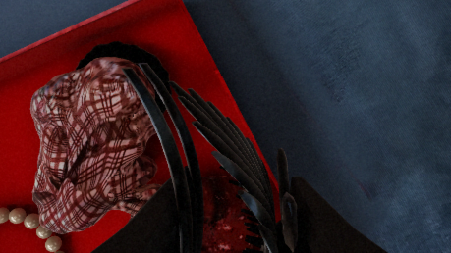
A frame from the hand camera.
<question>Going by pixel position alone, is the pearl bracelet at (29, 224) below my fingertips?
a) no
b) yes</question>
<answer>b</answer>
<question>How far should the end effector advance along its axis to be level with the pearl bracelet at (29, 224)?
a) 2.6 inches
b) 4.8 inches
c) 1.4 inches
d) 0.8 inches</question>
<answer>a</answer>
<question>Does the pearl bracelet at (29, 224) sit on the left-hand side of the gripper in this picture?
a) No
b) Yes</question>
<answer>b</answer>
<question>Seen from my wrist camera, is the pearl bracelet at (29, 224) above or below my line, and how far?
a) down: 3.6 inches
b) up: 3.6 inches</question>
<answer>a</answer>
